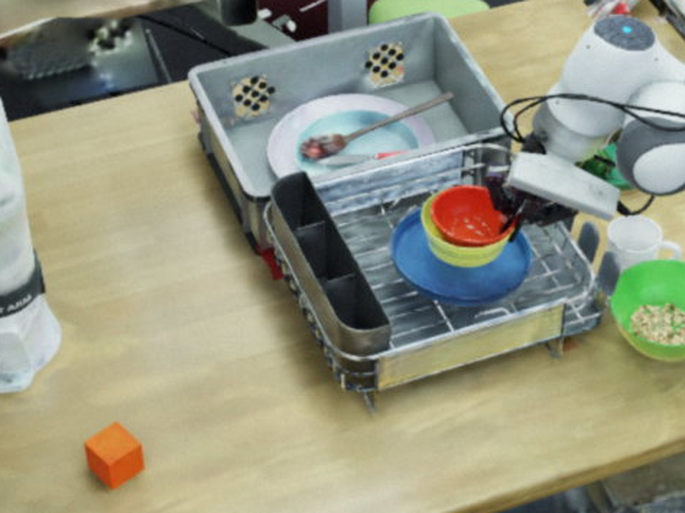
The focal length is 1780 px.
[request] What's the range from the camera to the dish rack located at <518, 330>?
A: 316 centimeters
B: 225 centimeters
[reply] B: 225 centimeters
[request] Say the depth of the yellow bowl located at <489, 252>.
A: 132 centimeters
B: 78 centimeters
C: 225 centimeters
D: 382 centimeters
[reply] C: 225 centimeters
[request] Give me the direct distance from the dish rack located at <518, 330> to the yellow bowl located at <489, 252>.
A: 7 centimeters
B: 27 centimeters
C: 17 centimeters
D: 11 centimeters
[reply] D: 11 centimeters
[request] ok so the surface at <588, 20> and the bright green bowl located at <645, 289>, which one is further away from the camera in this shot
A: the surface at <588, 20>
B: the bright green bowl located at <645, 289>
[reply] A: the surface at <588, 20>
[request] Give me the range from the camera to the surface at <72, 502>.
A: 218 centimeters
B: 380 centimeters
[reply] A: 218 centimeters
[request] Let me know whether the surface at <97, 243> is farther from the camera than 100 centimeters.
A: No
B: Yes
[reply] B: Yes
[request] Can you tell how far the surface at <658, 187> is from the camera?
A: 101 centimeters
B: 202 centimeters
[reply] B: 202 centimeters
